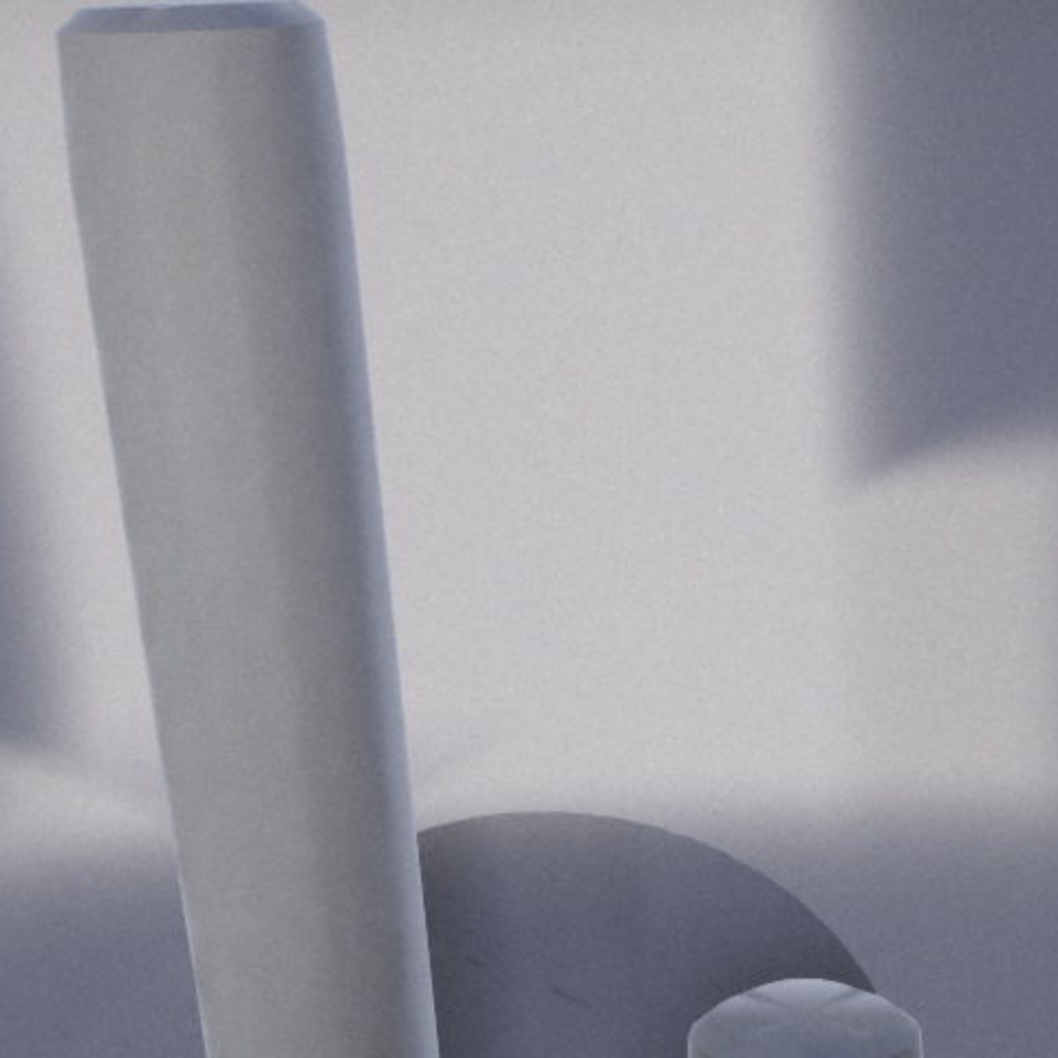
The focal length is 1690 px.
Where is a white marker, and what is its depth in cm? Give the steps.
Location: (289, 959)
Edge pixels: (180, 896), (420, 871)
Apparent size = √((420 − 180)² + (896 − 871)²) = 241 px
Actual size ≈ 1.3 cm
Distance from the camera = focal length × actual size ÷ apparent size = 1690 × 1.3 ÷ 241 = 9.1 cm
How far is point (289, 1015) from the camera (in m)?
0.093
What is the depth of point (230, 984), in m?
0.093
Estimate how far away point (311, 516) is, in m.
0.085
